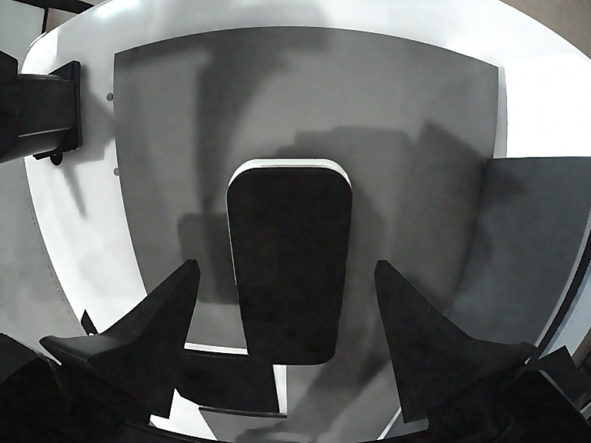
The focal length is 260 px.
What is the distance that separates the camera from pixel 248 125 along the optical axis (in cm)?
12.9

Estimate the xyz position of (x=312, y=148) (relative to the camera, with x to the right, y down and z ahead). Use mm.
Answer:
(9, -39, 133)

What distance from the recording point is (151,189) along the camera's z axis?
141 mm

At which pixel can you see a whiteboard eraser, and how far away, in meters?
(275, 224), 0.115 meters

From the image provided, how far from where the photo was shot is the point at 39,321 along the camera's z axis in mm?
355

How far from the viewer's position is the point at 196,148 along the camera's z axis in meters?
0.132

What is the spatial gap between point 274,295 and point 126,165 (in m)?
0.120

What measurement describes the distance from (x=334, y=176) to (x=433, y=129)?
7.5 cm

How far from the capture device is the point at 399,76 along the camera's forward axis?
0.117 m

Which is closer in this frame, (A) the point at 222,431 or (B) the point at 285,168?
(B) the point at 285,168

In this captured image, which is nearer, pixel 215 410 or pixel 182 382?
pixel 182 382

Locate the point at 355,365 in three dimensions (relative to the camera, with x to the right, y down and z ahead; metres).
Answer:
(0.053, 0.127, 0.199)

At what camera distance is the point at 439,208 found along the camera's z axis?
0.145 m

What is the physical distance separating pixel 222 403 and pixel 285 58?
1.047ft

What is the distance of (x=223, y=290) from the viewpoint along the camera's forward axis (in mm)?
167

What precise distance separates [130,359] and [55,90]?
16.2 centimetres

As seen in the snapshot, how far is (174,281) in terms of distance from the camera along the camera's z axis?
98mm

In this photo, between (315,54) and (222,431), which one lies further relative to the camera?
(222,431)
